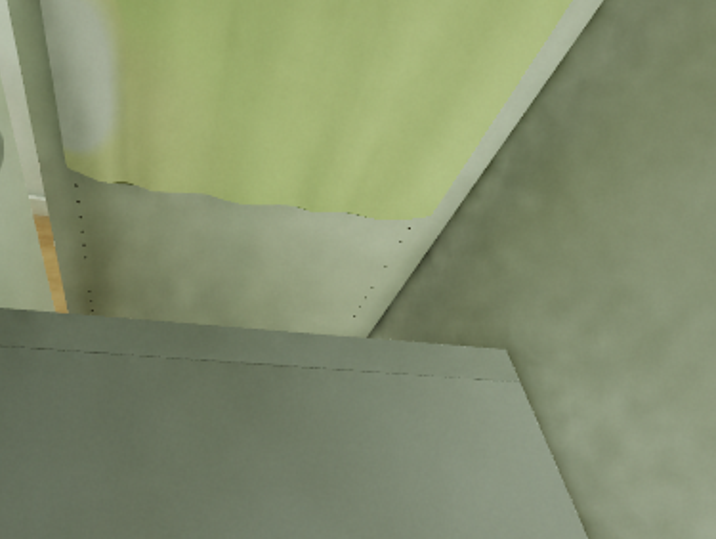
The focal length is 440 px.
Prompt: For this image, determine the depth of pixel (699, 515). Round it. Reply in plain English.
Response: Approximately 41 cm.

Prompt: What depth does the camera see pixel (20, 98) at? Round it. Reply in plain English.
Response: 102 cm from the camera.

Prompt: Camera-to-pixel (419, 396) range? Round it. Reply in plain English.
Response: That's 51 cm.

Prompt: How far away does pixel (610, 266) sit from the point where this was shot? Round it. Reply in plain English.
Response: Approximately 47 cm.

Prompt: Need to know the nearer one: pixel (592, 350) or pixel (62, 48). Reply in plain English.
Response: Closer: pixel (62, 48)

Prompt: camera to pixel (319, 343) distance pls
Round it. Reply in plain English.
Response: Roughly 50 cm from the viewpoint.

